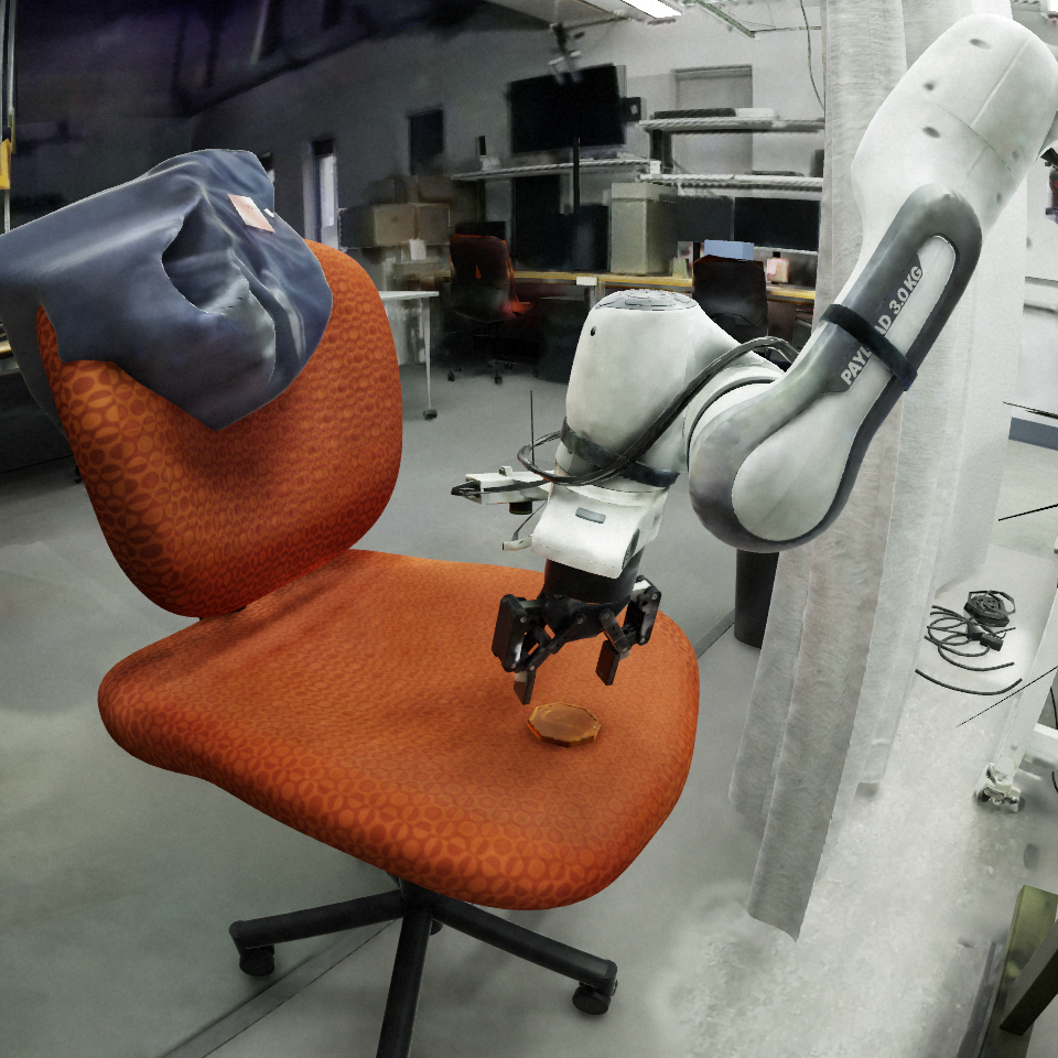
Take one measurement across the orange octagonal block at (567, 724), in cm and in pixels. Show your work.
True size ≈ 6.4 cm
Edges: (530, 716), (597, 732)
Size in pixels = √((597 − 530)² + (732 − 716)²) = 69 px
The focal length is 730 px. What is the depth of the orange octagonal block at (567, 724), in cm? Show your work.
Distance from the camera = focal length × true size / size in pixels = 730 × 6.4 / 69 = 67.7 cm
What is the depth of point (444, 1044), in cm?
83.9
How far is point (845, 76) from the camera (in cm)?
62.5
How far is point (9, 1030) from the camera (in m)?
0.73
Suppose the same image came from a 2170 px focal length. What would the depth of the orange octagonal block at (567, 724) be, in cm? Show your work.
Distance from the camera = focal length × true size / size in pixels = 2170 × 6.4 / 69 = 201.3 cm
